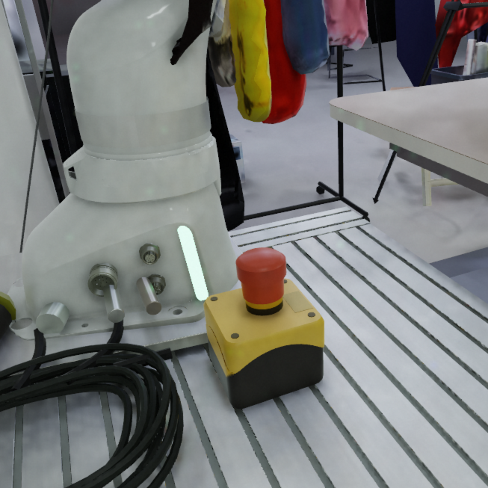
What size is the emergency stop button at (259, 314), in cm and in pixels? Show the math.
True size ≈ 11.2 cm
Endpoints: (239, 256), (286, 394)
Size in the image = sqrt((286 - 239)^2 + (394 - 256)^2) = 146 px
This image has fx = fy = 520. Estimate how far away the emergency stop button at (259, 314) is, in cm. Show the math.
Distance = focal length * true size / size in the image = 520 * 11.2 / 146 = 39.9 cm
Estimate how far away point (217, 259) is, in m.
0.49
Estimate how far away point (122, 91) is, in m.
0.40
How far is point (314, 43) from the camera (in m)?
1.79
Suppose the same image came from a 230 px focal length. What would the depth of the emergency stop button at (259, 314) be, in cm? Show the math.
Distance = focal length * true size / size in the image = 230 * 11.2 / 146 = 17.6 cm
